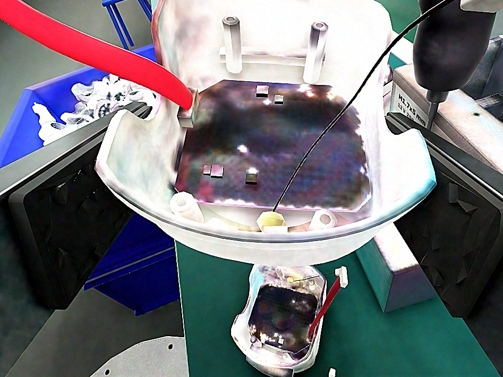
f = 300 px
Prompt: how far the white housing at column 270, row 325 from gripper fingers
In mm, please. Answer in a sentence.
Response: The white housing at column 270, row 325 sits 221 mm from the gripper's fingertips.

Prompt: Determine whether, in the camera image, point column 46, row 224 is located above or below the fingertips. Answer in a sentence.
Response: In the camera image, point column 46, row 224 is below the fingertips.

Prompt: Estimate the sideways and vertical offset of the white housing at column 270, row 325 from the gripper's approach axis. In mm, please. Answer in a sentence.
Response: Aligning the claw with the white housing at column 270, row 325 in the gripper's own frame takes 1 mm to the right and 202 mm down.

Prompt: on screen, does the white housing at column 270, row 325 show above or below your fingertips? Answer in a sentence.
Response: In the image, the white housing at column 270, row 325 is below the fingertips.

